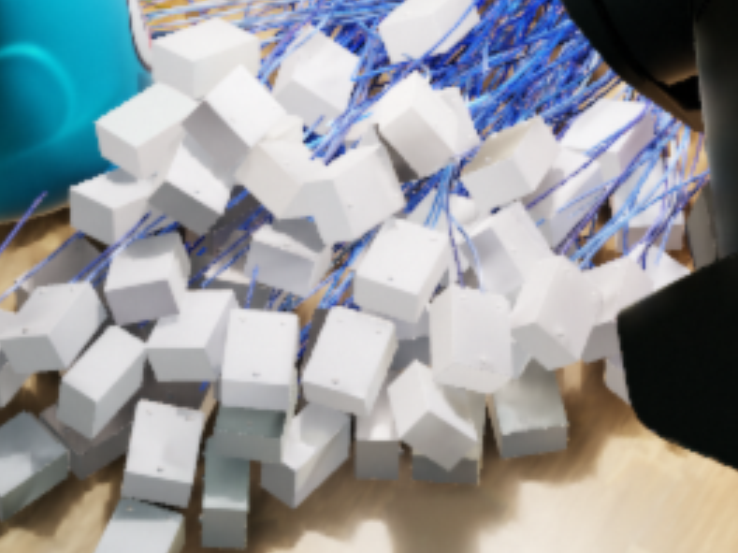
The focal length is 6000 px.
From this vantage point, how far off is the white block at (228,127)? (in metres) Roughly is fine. About 2.2 meters.
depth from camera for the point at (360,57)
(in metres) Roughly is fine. It's about 2.3 meters away.
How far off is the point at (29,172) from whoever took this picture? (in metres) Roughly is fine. The point at (29,172) sits about 2.2 meters away.
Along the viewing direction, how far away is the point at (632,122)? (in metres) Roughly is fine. About 2.3 meters from the camera.
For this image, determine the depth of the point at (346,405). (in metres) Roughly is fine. 2.2 meters from the camera.
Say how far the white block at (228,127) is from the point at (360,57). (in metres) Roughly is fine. Approximately 0.1 meters.
